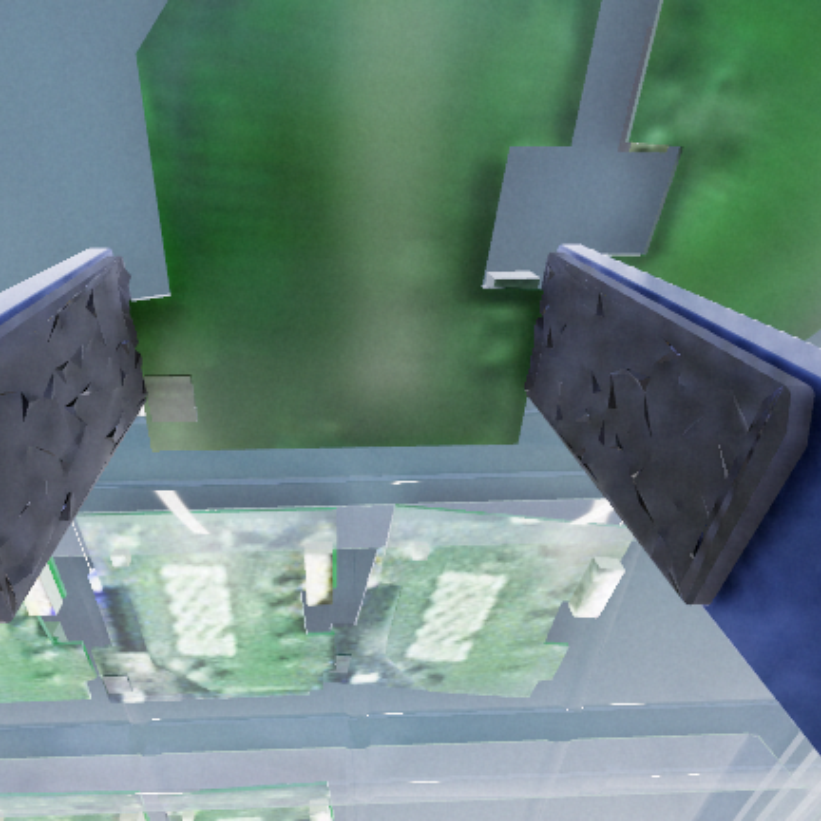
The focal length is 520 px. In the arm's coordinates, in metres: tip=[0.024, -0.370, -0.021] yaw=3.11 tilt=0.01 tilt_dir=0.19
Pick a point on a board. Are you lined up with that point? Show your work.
Board: pixel (126, 662)
Where the gripper would land: (334, 277)
Gap right in the image ≈ -0.071 m
Gap up in the image ≈ -0.125 m
Image right, in the arm's axes = (cos(yaw), sin(yaw)) = (cos(3.11), sin(3.11)) = (-1.000, 0.032)
Image up, in the arm's axes = (-sin(yaw), cos(yaw)) = (-0.032, -1.000)
Move = gap right · image right + gap up · image up = -0.071 · (-1.000, 0.032) + (-0.125) · (-0.032, -1.000) = (0.075, 0.123) m
New position = tip + move = (0.024, -0.370) + (0.075, 0.123) = (0.099, -0.247) m
Distance to move = √(0.075² + 0.123²) = 0.144 m
Lined up (within 0.02 m)? 0.144 ≥ 0.02, so no
